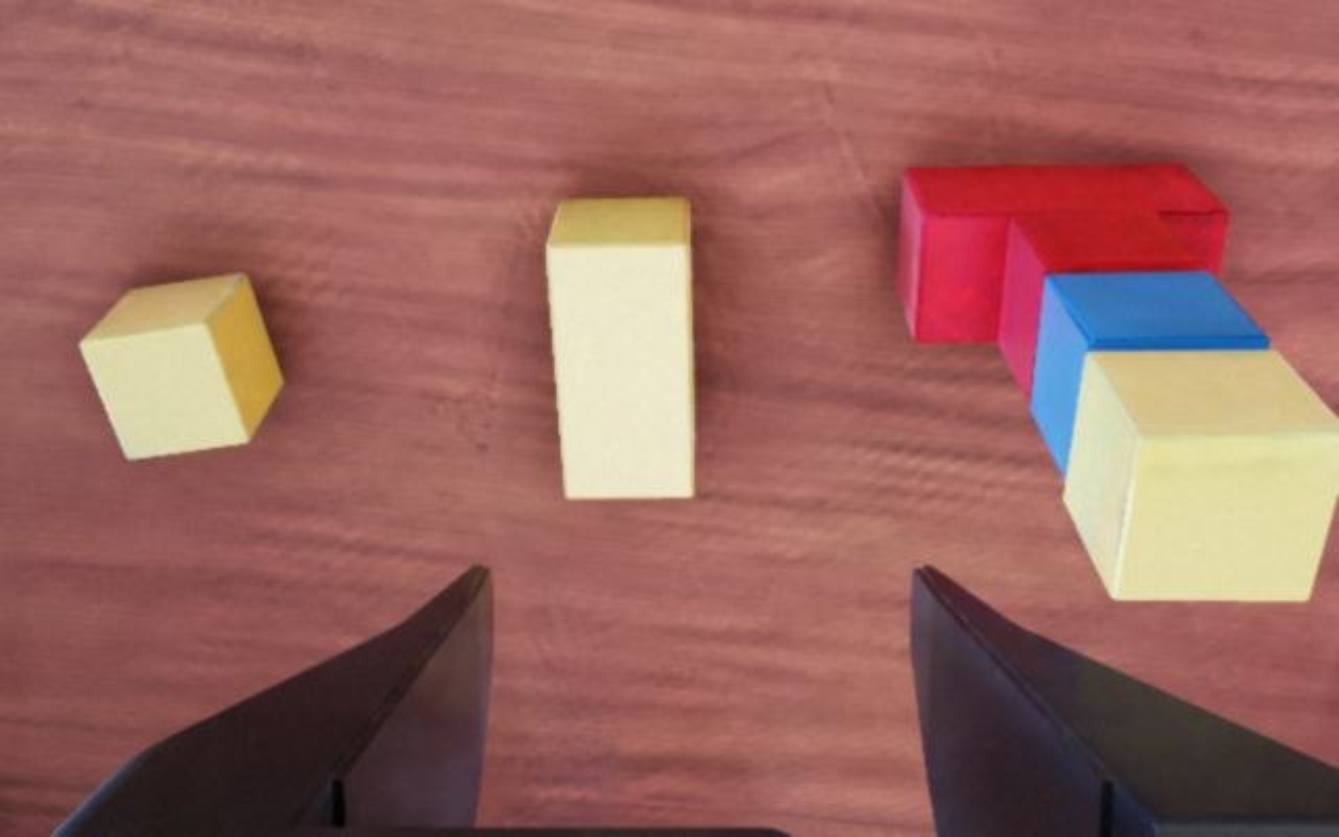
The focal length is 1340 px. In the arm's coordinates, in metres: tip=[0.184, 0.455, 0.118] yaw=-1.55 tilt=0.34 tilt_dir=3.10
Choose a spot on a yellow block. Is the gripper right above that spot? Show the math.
Yellow block: pixel (1201, 444)
Spot straight below the gripper: (701, 244)
Offset right in the image ≈ 0.071 m
Offset up in the image ≈ 0.015 m (measured parallel to the ground, though from here the point appears below the landing spot)
Image right, in the arm's axes = (cos(yaw), sin(yaw)) = (cos(-1.55), sin(-1.55)) = (0.021, -1.000)
Image up, in the arm's axes = (-sin(yaw), cos(yaw)) = (1.000, 0.021)
Move = offset right × image right + offset up × image up = 0.071 × (0.021, -1.000) + 0.015 × (1.000, 0.021) = (0.016, -0.071) m
New position = tip + move = (0.184, 0.455) + (0.016, -0.071) = (0.200, 0.384) m
Distance to move = √(0.016² + (-0.071)²) = 0.073 m
Lined up (within 0.02 m)? 0.073 ≥ 0.02, so no
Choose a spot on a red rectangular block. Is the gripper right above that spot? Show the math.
Red rectangular block: pixel (934, 231)
Spot straight below the gripper: (701, 244)
Offset right in the image ≈ 0.047 m
Offset up in the image ≈ 0.014 m
Image right, in the arm's axes = (cos(yaw), sin(yaw)) = (cos(-1.55), sin(-1.55)) = (0.021, -1.000)
Image up, in the arm's axes = (-sin(yaw), cos(yaw)) = (1.000, 0.021)
Move = offset right × image right + offset up × image up = 0.047 × (0.021, -1.000) + 0.014 × (1.000, 0.021) = (0.015, -0.047) m
New position = tip + move = (0.184, 0.455) + (0.015, -0.047) = (0.199, 0.408) m
Distance to move = √(0.015² + (-0.047)²) = 0.049 m
Lined up (within 0.02 m)? 0.049 ≥ 0.02, so no
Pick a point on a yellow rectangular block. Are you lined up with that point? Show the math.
Yellow rectangular block: pixel (614, 317)
Spot straight below the gripper: (701, 244)
Offset right in the image ≈ -0.018 m
Offset up in the image ≈ -0.006 m
Image right, in the arm's axes = (cos(yaw), sin(yaw)) = (cos(-1.55), sin(-1.55)) = (0.021, -1.000)
Image up, in the arm's axes = (-sin(yaw), cos(yaw)) = (1.000, 0.021)
Move = offset right × image right + offset up × image up = -0.018 × (0.021, -1.000) + (-0.006) × (1.000, 0.021) = (-0.006, 0.018) m
New position = tip + move = (0.184, 0.455) + (-0.006, 0.018) = (0.178, 0.473) m
Distance to move = √((-0.006)² + 0.018²) = 0.019 m
Lined up (within 0.02 m)? 0.019 < 0.02, so yes
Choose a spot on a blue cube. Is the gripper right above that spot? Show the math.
Blue cube: pixel (1187, 304)
Spot straight below the gripper: (701, 244)
Offset right in the image ≈ 0.082 m
Offset up in the image ≈ 0.017 m (measured parallel to the ground, though from here the point appears below the landing spot)
Image right, in the arm's axes = (cos(yaw), sin(yaw)) = (cos(-1.55), sin(-1.55)) = (0.021, -1.000)
Image up, in the arm's axes = (-sin(yaw), cos(yaw)) = (1.000, 0.021)
Move = offset right × image right + offset up × image up = 0.082 × (0.021, -1.000) + 0.017 × (1.000, 0.021) = (0.019, -0.082) m
New position = tip + move = (0.184, 0.455) + (0.019, -0.082) = (0.203, 0.373) m
Distance to move = √(0.019² + (-0.082)²) = 0.084 m
Lined up (within 0.02 m)? 0.084 ≥ 0.02, so no
